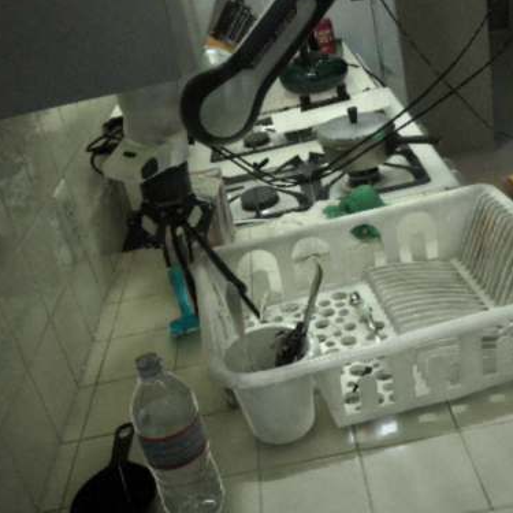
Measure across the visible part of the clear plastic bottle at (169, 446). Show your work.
Physical size ≈ 6.1 cm
Edges: (143, 455), (206, 434)
Apparent size = √((206 − 143)² + (455 − 434)²) = 66 px
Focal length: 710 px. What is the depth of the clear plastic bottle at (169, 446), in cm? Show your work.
Distance = focal length × physical size / apparent size = 710 × 6.1 / 66 = 65.6 cm
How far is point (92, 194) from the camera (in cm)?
122.0
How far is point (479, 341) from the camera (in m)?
0.77
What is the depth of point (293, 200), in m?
1.50
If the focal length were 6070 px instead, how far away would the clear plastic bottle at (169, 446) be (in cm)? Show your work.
Distance = focal length × physical size / apparent size = 6070 × 6.1 / 66 = 561.0 cm
